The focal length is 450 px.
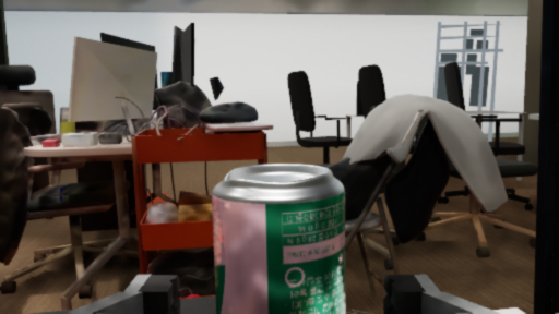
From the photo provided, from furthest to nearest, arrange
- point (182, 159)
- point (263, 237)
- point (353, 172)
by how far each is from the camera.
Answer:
point (353, 172)
point (182, 159)
point (263, 237)

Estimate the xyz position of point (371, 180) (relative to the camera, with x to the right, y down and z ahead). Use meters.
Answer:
(0.324, 0.083, 1.589)

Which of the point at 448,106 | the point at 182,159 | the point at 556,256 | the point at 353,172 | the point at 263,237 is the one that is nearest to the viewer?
the point at 263,237

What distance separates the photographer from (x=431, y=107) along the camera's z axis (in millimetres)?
1567

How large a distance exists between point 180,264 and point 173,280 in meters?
1.43

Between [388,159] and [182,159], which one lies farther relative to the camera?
[388,159]

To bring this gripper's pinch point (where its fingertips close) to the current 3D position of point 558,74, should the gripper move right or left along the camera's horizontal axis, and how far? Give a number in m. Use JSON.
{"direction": "right", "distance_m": 0.224}

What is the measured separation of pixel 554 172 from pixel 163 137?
1183mm

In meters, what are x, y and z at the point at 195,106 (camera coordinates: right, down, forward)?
(-0.341, -0.207, 1.845)

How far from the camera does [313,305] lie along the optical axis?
0.16m

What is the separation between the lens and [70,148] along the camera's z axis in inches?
67.28

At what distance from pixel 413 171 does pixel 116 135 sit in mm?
1200

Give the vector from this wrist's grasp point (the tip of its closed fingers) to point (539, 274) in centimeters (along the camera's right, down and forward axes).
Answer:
(22.0, 4.9, 21.5)

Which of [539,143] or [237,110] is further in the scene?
[237,110]

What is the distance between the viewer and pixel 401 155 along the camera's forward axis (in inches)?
59.43

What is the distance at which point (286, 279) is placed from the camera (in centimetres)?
15.6

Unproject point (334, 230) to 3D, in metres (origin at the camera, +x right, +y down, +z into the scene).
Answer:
(0.020, 0.027, 0.164)

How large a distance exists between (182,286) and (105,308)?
1454 mm

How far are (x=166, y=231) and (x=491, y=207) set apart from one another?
45.86 inches

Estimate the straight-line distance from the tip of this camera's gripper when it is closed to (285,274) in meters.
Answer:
0.02

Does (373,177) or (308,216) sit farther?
(373,177)

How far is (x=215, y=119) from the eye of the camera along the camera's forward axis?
5.129 feet

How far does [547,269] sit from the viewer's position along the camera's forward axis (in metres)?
0.38

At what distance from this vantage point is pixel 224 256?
165mm

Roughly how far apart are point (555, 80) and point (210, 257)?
133.6cm

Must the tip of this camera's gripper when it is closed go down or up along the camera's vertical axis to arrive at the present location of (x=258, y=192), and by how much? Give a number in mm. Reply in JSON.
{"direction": "up", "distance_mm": 38}

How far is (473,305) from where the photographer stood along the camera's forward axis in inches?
5.36
